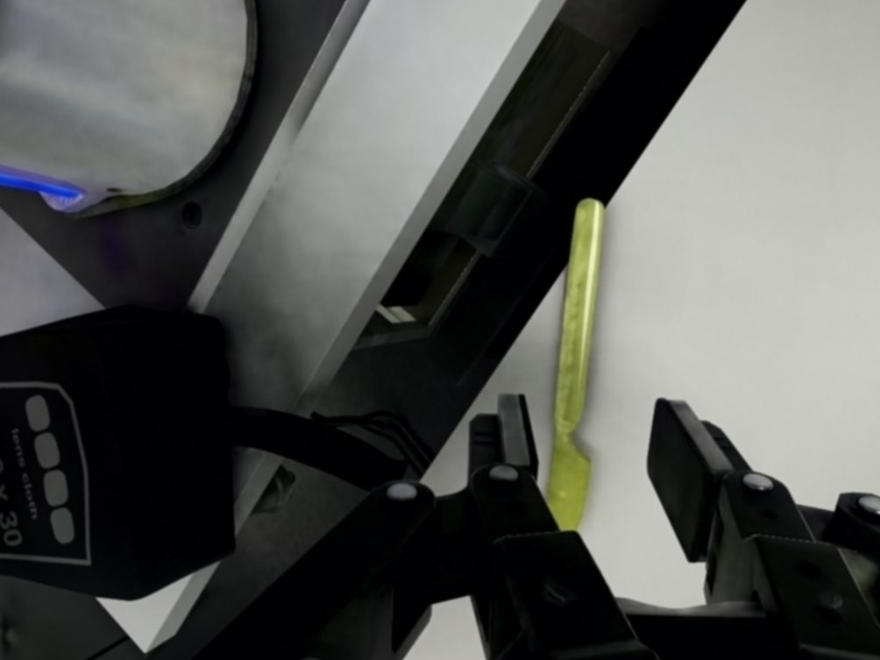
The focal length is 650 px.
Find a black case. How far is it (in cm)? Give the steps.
Position in the image: (81, 421)
Edges: (166, 312), (166, 586)
Apparent size = 586 - 312 = 274 px
Real size ≈ 13.3 cm
Depth = focal length · real size / apparent size = 650 · 13.3 / 274 = 31.6 cm
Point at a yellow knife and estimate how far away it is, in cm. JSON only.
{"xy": [571, 393], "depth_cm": 30.1}
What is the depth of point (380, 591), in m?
0.097
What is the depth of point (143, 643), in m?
0.397
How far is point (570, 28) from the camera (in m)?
0.884
